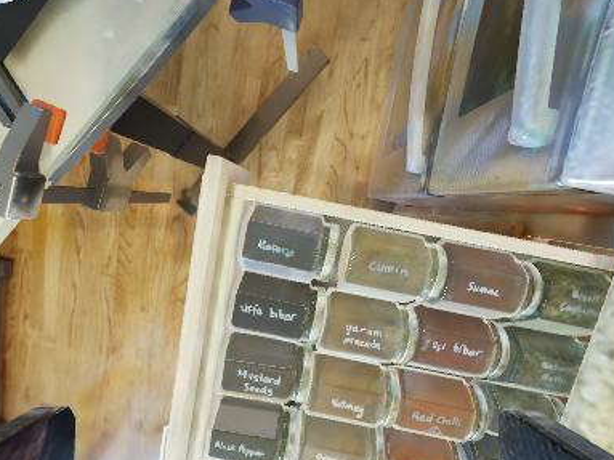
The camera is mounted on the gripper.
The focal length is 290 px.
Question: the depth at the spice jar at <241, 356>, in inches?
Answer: It's about 12.3 in away.

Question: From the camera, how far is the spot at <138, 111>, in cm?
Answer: The spot at <138, 111> sits about 43.4 cm away.

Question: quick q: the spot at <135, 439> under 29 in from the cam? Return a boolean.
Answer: false

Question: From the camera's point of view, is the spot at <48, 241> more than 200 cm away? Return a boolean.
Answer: false

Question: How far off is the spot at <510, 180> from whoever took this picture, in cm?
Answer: 32.4 cm, roughly.

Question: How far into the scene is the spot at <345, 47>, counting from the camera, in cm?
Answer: Approximately 108.2 cm.

